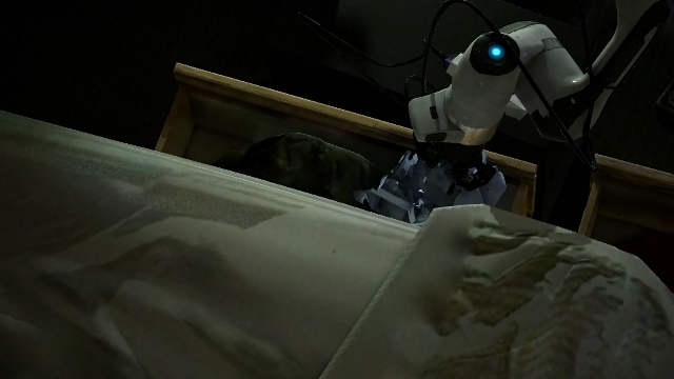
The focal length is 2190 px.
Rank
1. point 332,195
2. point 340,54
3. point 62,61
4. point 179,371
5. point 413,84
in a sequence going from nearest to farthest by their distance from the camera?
point 179,371 → point 340,54 → point 332,195 → point 413,84 → point 62,61

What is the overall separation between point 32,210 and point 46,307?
0.143m

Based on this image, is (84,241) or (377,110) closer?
(84,241)

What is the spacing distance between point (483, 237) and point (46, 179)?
60.7 centimetres

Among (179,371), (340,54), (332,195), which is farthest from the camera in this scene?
(332,195)

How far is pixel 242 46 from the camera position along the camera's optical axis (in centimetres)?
438.3

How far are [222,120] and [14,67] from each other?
0.882 meters

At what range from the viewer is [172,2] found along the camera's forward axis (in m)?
4.428

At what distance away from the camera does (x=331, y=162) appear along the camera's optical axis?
136.46 inches

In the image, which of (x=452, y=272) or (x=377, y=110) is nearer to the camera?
(x=452, y=272)

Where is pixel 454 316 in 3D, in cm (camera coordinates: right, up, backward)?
(15.5, -16.8, -289.9)

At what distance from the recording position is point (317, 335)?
9.548ft

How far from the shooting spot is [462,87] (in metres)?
3.068

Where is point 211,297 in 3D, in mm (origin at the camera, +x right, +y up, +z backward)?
(-169, -145, -2938)

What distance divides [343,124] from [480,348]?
2.419 feet

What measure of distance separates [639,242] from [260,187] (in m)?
0.796

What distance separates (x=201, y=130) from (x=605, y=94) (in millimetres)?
877

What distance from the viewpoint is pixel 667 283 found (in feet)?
11.483

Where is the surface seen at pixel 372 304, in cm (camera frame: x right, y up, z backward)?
(4.7, -15.4, -291.9)

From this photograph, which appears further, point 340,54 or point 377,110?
point 377,110

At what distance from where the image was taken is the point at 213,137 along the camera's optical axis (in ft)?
12.136

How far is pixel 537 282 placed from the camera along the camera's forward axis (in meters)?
2.904

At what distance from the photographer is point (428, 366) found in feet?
9.433
